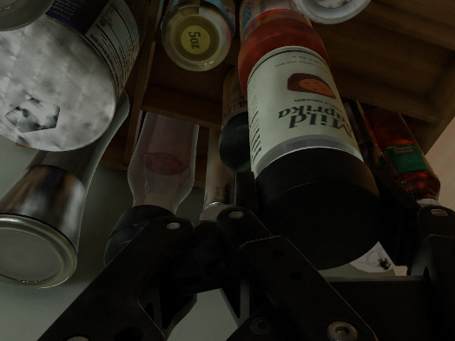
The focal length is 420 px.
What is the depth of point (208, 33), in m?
0.28
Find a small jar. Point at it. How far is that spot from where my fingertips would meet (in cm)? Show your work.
Where the fingertips would meet: at (307, 190), depth ≈ 17.4 cm
Small jar: at (210, 29), depth ≈ 27.4 cm
Ahead = object depth − fingertip depth = 27.4 − 17.4 = 10.0 cm
Right of the fingertips ≈ -4.7 cm
Down from the fingertips ≈ -10.4 cm
Straight-line distance = √(ahead² + right² + down²) = √(10.0² + (-4.7)² + (-10.4)²) = 15.2 cm
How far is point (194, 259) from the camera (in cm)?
11.9
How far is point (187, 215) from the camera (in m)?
0.39
